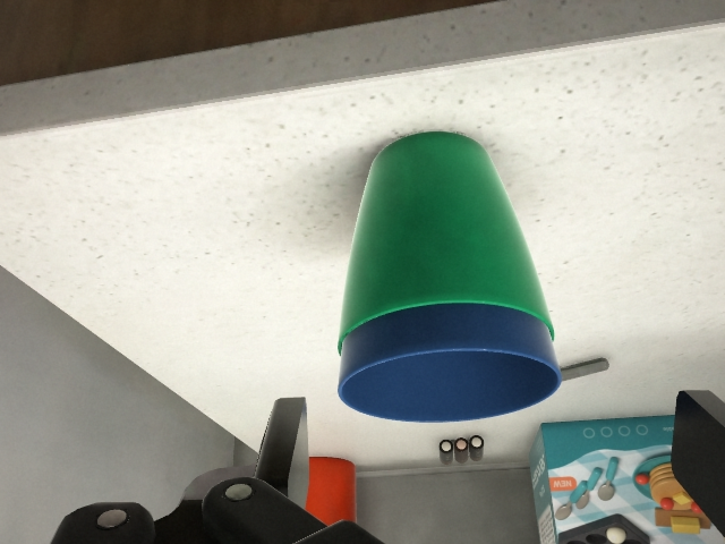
Work out how far the green cup seen at (x=433, y=222) is from the camera's viewpoint.
Answer: I'd estimate 23.3 cm.
Work out how far the blue cup seen at (x=394, y=353) is from the camera's viewpoint.
Answer: I'd estimate 21.2 cm.
Work out how far point (x=664, y=98) is from the camera's viewpoint.
Answer: I'd estimate 25.3 cm.
Work out how far point (x=717, y=271) is from the camera's viewpoint.
Answer: I'd estimate 37.3 cm.
Work out how far point (x=465, y=66) is from the camera's viewpoint.
Answer: I'd estimate 23.8 cm.
Work out how far point (x=122, y=253) is from the camera's viewpoint.
Answer: I'd estimate 34.4 cm.
